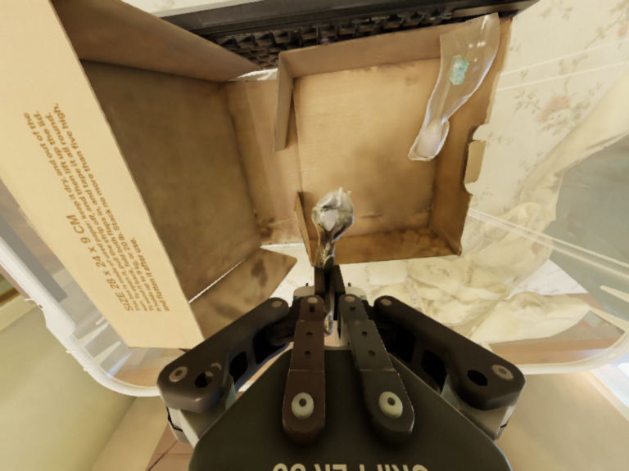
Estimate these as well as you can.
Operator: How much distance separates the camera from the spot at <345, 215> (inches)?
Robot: about 5 inches
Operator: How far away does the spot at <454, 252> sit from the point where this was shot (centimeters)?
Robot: about 35 centimeters
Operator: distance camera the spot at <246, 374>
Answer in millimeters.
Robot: about 97 millimeters
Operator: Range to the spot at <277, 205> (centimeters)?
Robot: about 40 centimeters
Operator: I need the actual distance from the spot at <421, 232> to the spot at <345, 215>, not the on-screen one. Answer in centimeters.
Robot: about 33 centimeters
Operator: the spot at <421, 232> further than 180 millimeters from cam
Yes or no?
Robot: yes
